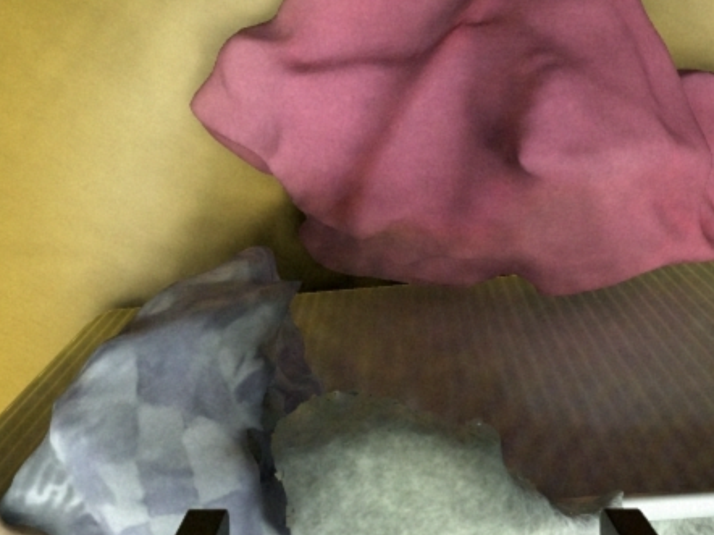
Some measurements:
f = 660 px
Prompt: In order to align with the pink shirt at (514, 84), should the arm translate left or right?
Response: From what I can see, right.

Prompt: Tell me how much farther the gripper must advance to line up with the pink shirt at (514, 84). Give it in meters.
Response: About 0.09 meters.

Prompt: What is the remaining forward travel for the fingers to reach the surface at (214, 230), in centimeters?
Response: That'd be 19 centimeters.

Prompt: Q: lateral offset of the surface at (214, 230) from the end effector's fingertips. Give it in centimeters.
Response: That's 9 centimeters to the left.

